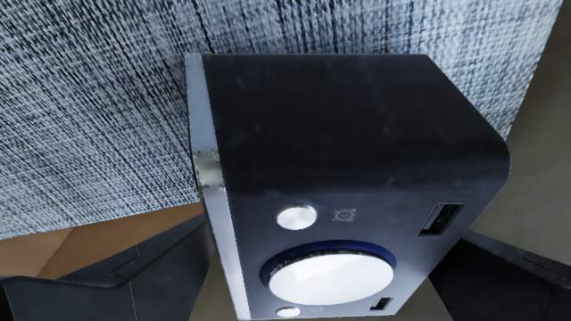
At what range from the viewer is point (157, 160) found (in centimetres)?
14.6

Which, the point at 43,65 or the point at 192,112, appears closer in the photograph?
the point at 192,112

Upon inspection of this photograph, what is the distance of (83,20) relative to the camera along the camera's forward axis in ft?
0.326

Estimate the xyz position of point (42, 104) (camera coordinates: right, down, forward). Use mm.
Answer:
(-105, -24, 121)

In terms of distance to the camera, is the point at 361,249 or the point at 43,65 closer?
the point at 361,249

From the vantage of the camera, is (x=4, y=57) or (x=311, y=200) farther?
(x=4, y=57)

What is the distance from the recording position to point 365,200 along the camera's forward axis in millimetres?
64

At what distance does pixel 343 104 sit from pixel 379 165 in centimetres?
2.0

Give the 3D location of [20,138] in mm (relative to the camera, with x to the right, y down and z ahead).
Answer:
(-126, -10, 133)

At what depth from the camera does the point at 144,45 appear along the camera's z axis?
106 millimetres

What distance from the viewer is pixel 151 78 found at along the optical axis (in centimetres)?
11.5

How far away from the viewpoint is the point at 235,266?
0.273 feet

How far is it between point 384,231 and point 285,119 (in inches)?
1.54

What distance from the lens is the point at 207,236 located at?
95 mm

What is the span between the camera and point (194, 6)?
3.84 inches

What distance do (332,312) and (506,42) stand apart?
0.411 feet

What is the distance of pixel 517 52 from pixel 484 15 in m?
0.023
